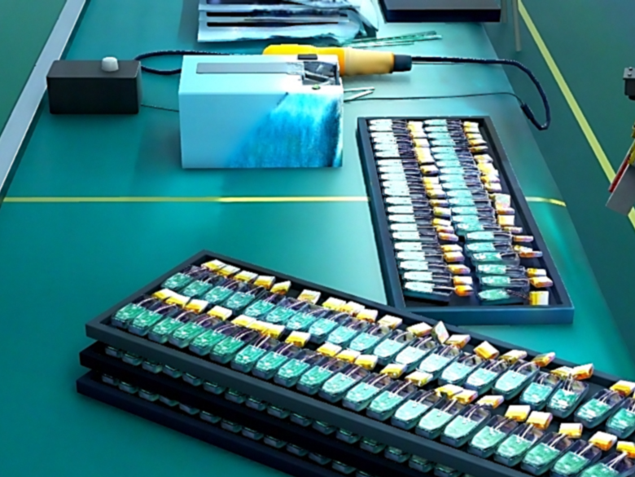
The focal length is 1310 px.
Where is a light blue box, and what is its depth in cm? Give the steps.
Position in the image: (216, 118)
Edges: (179, 111), (343, 110)
Apparent size = √((343 - 179)² + (111 - 110)²) = 164 px
Real size ≈ 18.3 cm
Depth = focal length × real size / apparent size = 1310 × 18.3 / 164 = 146.2 cm
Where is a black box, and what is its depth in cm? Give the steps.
Position in the image: (107, 82)
Edges: (47, 85), (142, 85)
Apparent size = 142 - 47 = 95 px
Real size ≈ 11.7 cm
Depth = focal length × real size / apparent size = 1310 × 11.7 / 95 = 161.3 cm
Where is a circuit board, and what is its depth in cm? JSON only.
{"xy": [418, 288], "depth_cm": 121.4}
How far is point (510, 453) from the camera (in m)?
0.921
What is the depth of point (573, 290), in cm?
125.6
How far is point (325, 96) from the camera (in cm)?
145.7
